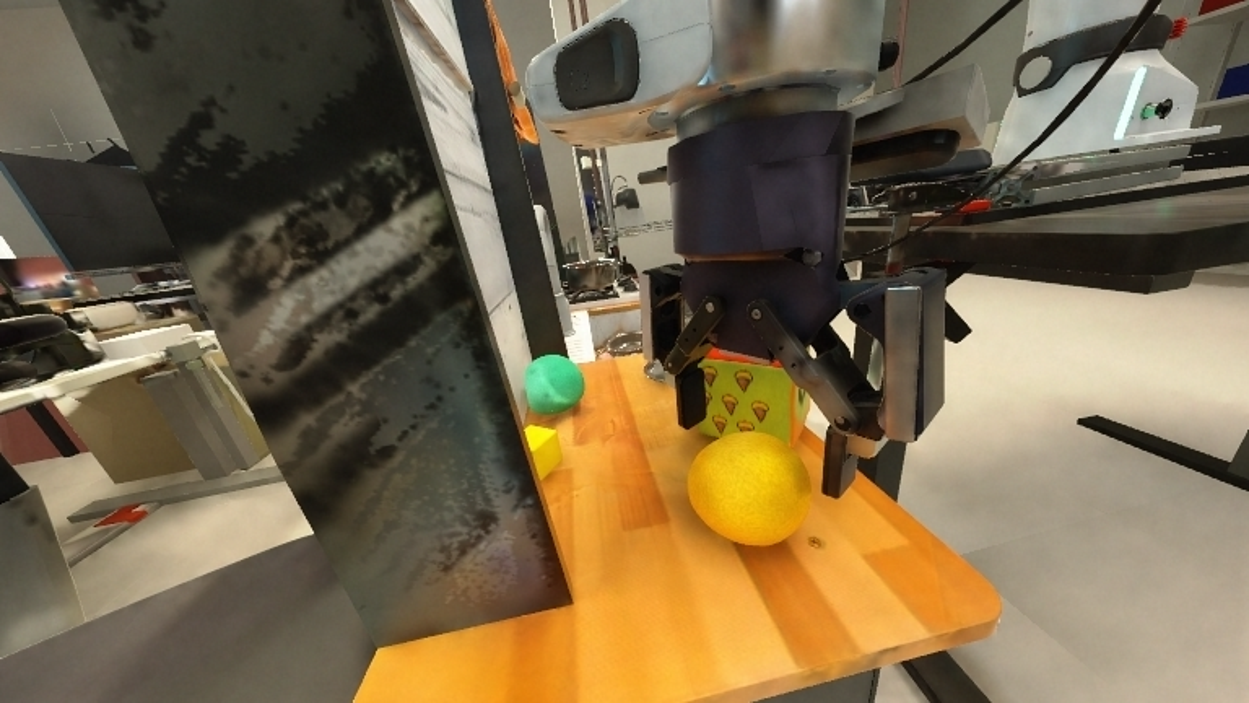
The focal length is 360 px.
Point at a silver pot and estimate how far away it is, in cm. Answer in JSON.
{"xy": [600, 279], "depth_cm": 86.1}
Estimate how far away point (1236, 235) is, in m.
0.229
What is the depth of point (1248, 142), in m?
0.650
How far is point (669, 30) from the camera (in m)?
0.116
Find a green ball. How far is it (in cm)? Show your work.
Pixel: (547, 384)
Endpoints: (525, 384), (585, 384)
Size in pixels = 585 − 525 = 60 px
Physical size ≈ 6.0 cm
Depth = focal length × physical size / size in pixels = 360 × 6.0 / 60 = 36.0 cm
